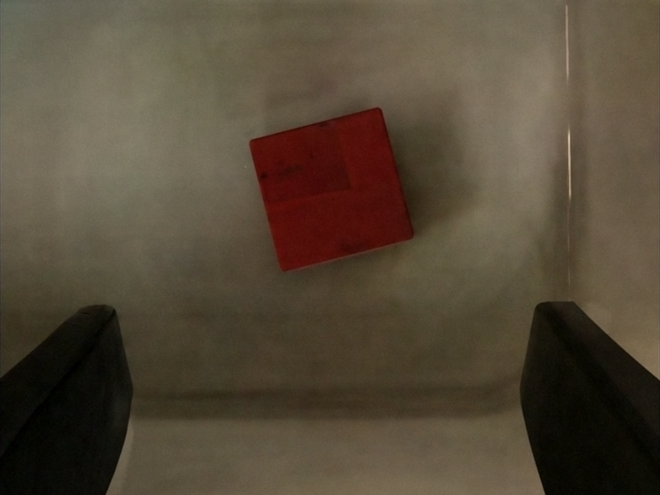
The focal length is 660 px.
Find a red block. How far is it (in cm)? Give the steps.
Location: (310, 182)
Edges: (314, 123), (348, 257)
Size in pixels = sqrt((348 - 314)**2 + (257 - 123)**2) = 138 px
Actual size ~ 5.0 cm
Distance = focal length * actual size / size in pixels = 660 * 5.0 / 138 = 23.9 cm
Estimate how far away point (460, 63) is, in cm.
28.7
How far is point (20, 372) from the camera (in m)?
0.089
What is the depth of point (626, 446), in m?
0.079
